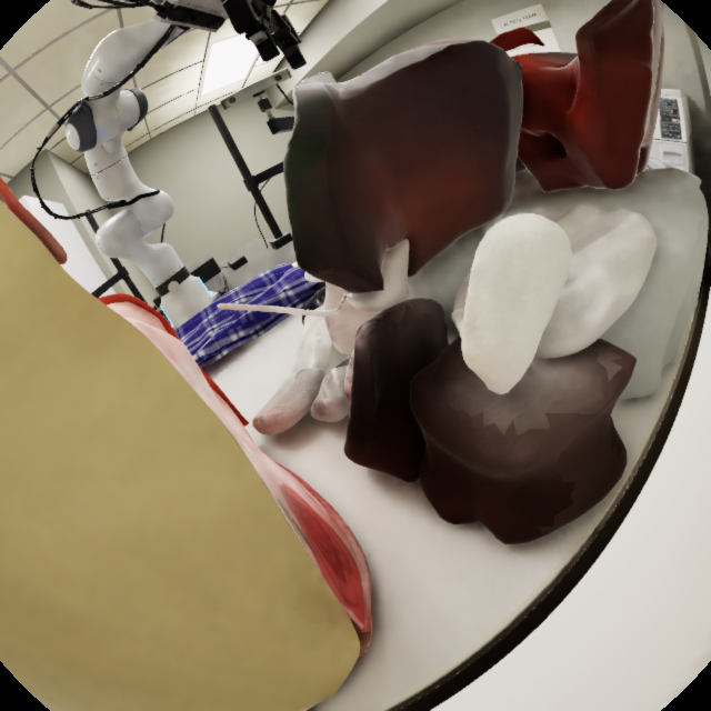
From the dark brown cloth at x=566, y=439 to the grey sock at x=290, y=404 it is 21.9 centimeters.
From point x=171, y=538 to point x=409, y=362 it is 15.4 centimeters.
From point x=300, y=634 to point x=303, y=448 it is 16.7 centimeters.
